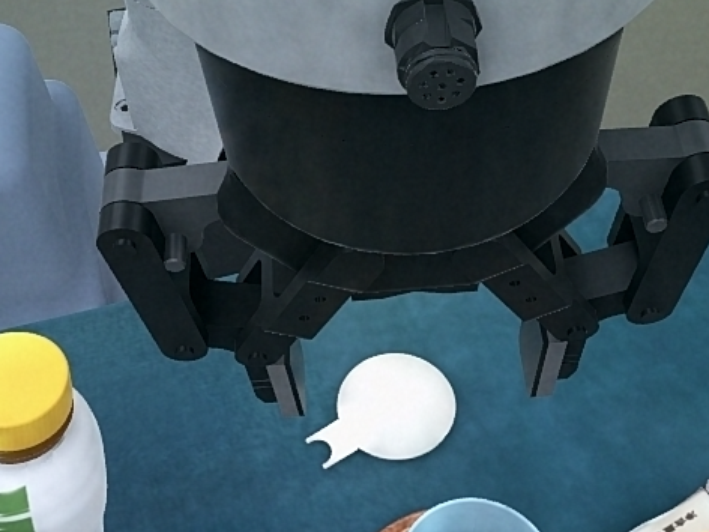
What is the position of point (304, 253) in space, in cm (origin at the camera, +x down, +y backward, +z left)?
(-0.3, -20.4, 1.1)

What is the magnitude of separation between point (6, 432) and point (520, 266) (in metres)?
0.19

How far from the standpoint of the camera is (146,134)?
0.74 meters

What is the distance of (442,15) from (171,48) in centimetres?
58.2

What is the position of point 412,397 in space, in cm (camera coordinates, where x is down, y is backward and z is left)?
(9.0, -61.9, -3.9)

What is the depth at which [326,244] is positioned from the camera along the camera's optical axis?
0.643ft

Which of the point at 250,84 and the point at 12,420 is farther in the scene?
the point at 12,420

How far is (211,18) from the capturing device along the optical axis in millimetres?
119

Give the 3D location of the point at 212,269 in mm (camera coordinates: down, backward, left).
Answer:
(3, -834, 130)

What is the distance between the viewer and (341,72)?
0.12 m

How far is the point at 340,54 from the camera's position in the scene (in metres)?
0.11

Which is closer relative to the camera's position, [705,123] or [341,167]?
[341,167]

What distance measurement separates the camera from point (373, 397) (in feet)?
2.03

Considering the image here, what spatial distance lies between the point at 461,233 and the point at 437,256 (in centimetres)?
5.1

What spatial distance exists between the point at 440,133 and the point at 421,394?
499mm

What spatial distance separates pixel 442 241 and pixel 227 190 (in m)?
0.05

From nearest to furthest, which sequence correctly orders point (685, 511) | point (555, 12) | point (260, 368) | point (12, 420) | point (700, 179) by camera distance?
point (555, 12) → point (700, 179) → point (260, 368) → point (12, 420) → point (685, 511)

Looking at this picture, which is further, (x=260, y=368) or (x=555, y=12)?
(x=260, y=368)

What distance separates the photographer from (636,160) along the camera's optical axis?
193mm

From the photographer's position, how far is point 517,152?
143 mm

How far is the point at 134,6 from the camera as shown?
0.64m

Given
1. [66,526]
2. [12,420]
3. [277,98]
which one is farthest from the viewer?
[66,526]

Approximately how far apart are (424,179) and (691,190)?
0.08m
